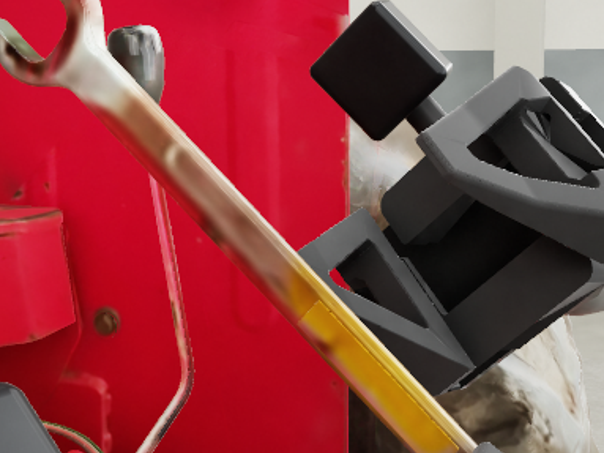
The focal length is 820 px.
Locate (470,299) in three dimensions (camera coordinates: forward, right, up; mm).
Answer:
(275, 56, -24)

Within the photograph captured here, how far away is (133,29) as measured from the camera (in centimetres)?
57.7

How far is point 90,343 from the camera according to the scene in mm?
816

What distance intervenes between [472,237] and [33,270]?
53.5 centimetres

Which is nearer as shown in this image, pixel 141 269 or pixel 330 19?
pixel 330 19

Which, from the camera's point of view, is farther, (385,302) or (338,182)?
(338,182)

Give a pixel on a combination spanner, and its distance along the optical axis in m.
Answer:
(384, 387), 0.201 m

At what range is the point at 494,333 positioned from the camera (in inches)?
10.61

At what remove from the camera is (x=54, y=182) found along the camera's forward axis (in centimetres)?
80.4

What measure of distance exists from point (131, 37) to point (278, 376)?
32.8cm

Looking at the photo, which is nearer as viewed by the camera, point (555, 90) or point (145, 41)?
point (555, 90)

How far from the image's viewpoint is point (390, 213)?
11.58 inches

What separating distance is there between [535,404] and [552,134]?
622mm

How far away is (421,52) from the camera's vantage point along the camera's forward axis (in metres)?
0.313

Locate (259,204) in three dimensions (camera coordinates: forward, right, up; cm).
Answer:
(72.3, -3.7, 2.0)

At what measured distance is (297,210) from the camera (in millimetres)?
711

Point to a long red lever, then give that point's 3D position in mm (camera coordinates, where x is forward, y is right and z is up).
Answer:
(177, 314), at (606, -90, -63)

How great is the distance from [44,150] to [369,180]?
0.319 metres

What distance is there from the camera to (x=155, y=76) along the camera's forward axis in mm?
585
